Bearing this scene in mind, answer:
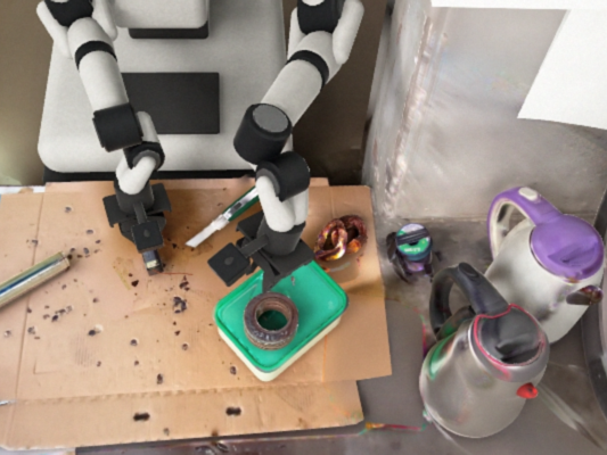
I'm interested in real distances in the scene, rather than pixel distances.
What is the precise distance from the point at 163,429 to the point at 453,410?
445 mm

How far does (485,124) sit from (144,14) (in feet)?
2.002

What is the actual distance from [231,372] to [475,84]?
592 millimetres

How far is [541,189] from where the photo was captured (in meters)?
1.269

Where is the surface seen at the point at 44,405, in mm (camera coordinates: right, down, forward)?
(-401, 277, 1099)

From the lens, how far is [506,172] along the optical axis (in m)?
1.218

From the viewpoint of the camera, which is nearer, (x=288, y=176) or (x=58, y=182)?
(x=288, y=176)

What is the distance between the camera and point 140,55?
55.21 inches

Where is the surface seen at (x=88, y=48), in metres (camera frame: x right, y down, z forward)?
(-0.339, -0.283, 1.114)

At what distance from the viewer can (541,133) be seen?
44.61 inches

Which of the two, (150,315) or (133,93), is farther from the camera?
(133,93)

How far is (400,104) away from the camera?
43.14 inches

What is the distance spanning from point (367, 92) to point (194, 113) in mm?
482

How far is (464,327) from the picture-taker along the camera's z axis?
0.998m

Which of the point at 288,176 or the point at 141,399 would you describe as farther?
the point at 141,399

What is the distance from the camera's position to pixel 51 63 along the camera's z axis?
1.397 meters

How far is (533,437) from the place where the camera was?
3.684ft

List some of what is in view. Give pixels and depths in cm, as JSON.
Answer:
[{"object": "copper wire coil", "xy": [342, 248], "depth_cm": 123.9}, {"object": "steel kettle", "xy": [506, 363], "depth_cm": 93.5}, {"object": "bicycle wheel", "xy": [598, 338], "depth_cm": 116.6}]
